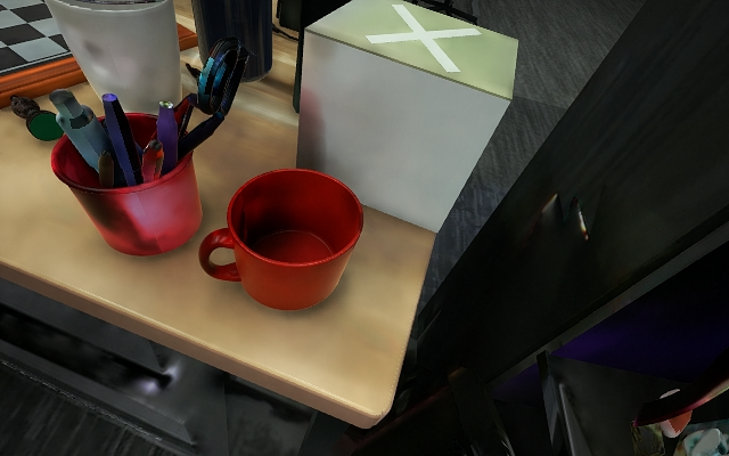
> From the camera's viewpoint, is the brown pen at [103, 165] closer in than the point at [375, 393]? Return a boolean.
true
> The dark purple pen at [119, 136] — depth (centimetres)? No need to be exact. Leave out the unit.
21
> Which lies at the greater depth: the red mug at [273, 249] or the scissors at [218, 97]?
red mug
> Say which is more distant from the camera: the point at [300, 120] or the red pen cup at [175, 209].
point at [300, 120]
